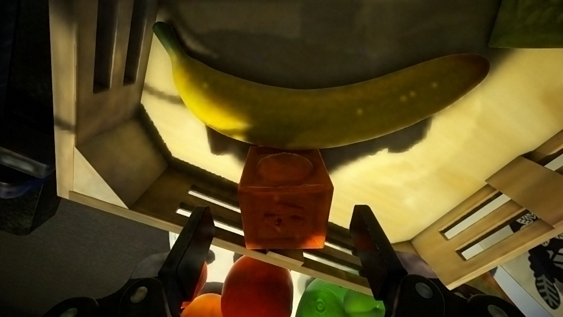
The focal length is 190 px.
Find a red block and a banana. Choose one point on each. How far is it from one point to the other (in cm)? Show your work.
Red block: at (272, 197), depth: about 11.2 cm
Banana: at (225, 103), depth: about 9.9 cm
Offset across the image: about 5.7 cm
Depth offset = 11.2 - 9.9 = 1.3 cm
Total distance = sqrt(offset across the image^2 + depth offset^2) = sqrt(5.7^2 + 1.3^2) = 5.8 cm
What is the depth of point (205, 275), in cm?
20.7
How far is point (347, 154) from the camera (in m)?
0.155
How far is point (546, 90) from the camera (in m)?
0.130
